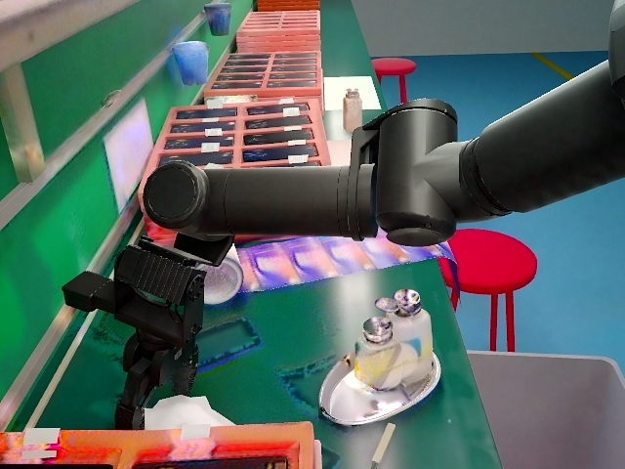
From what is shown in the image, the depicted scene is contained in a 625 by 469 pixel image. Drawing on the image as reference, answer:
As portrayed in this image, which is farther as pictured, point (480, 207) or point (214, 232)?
point (214, 232)

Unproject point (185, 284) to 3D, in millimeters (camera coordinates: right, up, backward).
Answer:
(-136, -54, -656)

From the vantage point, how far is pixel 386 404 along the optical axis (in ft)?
2.719

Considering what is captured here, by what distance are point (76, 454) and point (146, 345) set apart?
0.136 meters

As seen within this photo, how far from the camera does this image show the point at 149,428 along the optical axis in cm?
79.8

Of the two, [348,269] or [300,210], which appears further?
[348,269]

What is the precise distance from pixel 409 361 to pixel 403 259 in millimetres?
347

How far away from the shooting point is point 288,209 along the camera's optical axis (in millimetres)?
627

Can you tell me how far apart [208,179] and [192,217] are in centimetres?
4.6

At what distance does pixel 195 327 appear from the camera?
2.332ft

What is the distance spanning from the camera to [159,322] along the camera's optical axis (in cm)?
71.1

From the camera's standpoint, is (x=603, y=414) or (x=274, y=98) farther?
(x=274, y=98)

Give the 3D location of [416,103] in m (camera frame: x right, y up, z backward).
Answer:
(0.099, 0.125, -0.581)

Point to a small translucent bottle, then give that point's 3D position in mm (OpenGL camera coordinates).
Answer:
(379, 366), at (90, -177, -820)

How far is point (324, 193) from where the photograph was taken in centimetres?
61.7

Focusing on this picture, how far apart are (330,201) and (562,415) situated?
91.4 centimetres

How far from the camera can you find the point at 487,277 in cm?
163.2

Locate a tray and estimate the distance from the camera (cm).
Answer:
(262, 92), 193.1 cm

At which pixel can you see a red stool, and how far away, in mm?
(495, 276), 1639 mm

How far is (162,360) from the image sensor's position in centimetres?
70.8

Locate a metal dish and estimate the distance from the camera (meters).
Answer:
(350, 405), 0.827 meters

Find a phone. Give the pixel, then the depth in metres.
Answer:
(292, 150), 1.374 metres
